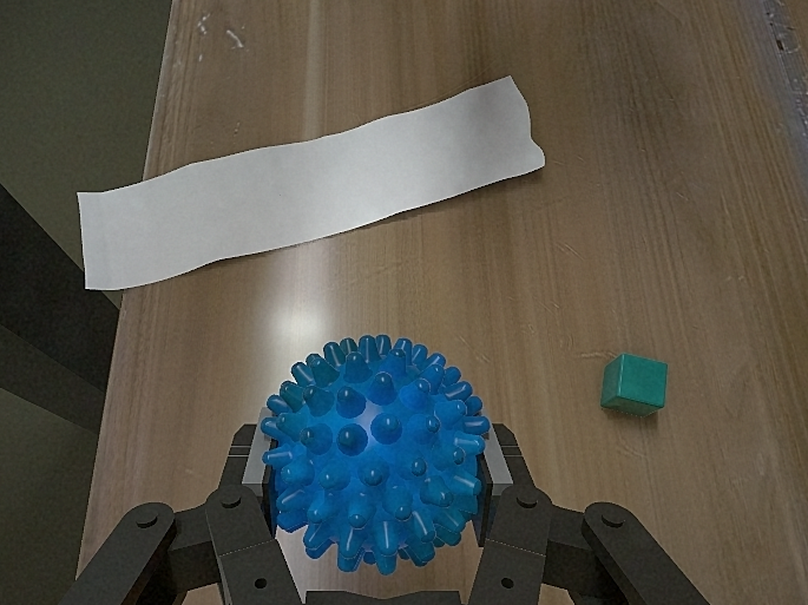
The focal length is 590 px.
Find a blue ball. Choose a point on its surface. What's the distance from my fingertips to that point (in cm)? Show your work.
Where the fingertips would meet: pixel (373, 437), depth ≈ 18.2 cm
Blue ball: pixel (378, 438), depth ≈ 14.4 cm
Ahead = object depth - fingertip depth = 14.4 - 18.2 = -3.8 cm
Right of the fingertips ≈ 0.0 cm
Down from the fingertips ≈ -0.6 cm
Total distance = √(ahead² + right² + down²) = √((-3.8)² + 0.0² + (-0.6)²) = 3.8 cm
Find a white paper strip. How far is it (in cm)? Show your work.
Position in the image: (198, 197)
Opposite edges: (82, 246), (530, 125)
Span in pixels = √((530 - 82)² + (246 - 125)²) = 464 px
Real span ≈ 31.0 cm
Depth = focal length × real span / span in pixels = 590 × 31.0 / 464 = 39.4 cm
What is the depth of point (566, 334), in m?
0.366
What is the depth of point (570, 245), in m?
0.388
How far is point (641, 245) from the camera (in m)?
0.388
